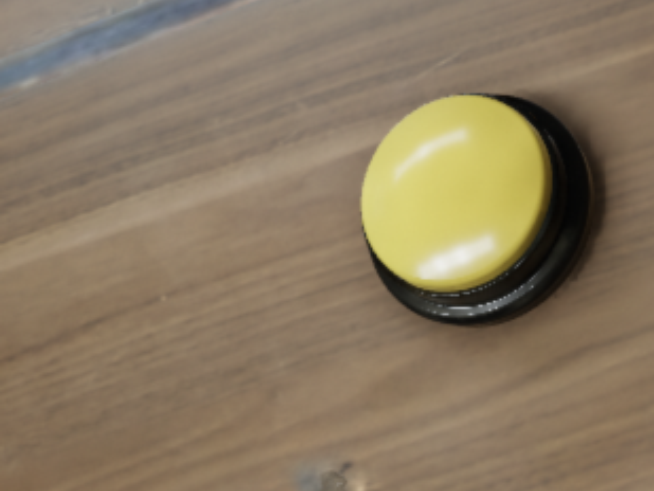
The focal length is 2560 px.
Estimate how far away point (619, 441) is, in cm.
89.3
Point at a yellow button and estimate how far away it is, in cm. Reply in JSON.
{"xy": [494, 244], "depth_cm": 90.0}
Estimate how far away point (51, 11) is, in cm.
105.5
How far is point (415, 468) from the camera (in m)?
0.92
